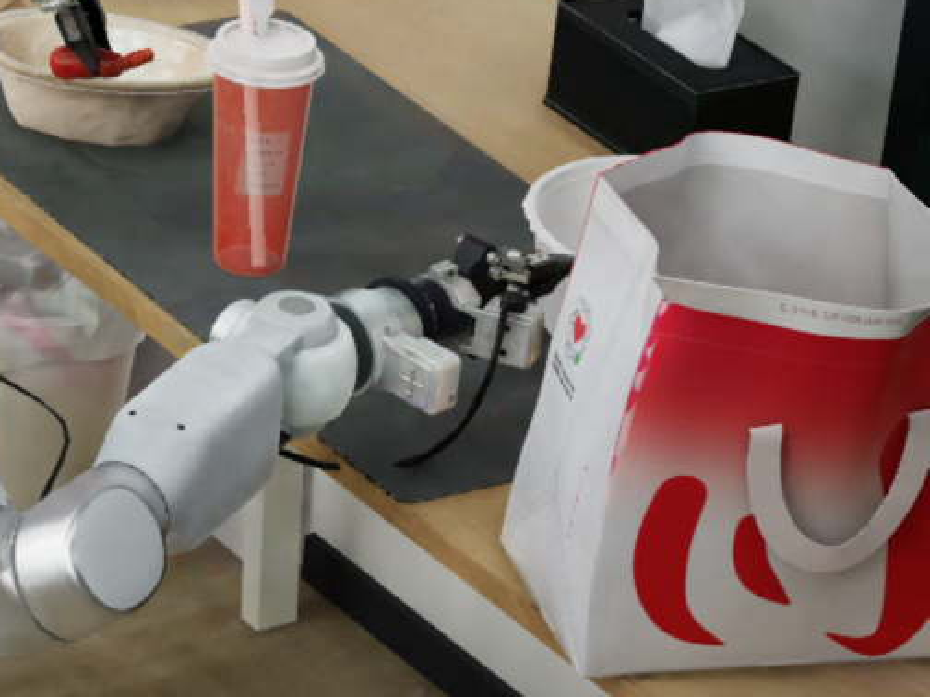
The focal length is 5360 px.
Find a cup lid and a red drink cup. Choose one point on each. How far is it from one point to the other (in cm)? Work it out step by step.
Cup lid: pixel (262, 58), depth ≈ 409.4 cm
Red drink cup: pixel (246, 135), depth ≈ 412.5 cm
Offset across the image ≈ 6.0 cm
Depth offset = 412.5 - 409.4 = 3.1 cm
Distance = √(offset across the image² + depth offset²) = √(6.0² + 3.1²) = 6.8 cm
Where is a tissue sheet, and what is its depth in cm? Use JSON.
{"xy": [694, 24], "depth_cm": 443.4}
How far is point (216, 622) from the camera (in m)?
5.18
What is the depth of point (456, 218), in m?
4.32
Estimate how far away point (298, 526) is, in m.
5.14
